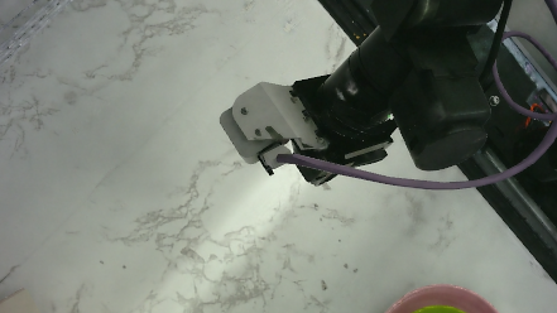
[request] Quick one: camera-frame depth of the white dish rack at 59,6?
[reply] approx. 39.4 inches
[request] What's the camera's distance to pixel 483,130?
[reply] approx. 32.0 inches
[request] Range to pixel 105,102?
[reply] approx. 43.1 inches
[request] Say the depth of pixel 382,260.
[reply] approx. 47.3 inches
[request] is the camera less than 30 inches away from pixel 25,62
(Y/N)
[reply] N
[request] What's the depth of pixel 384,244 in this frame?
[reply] approx. 47.5 inches
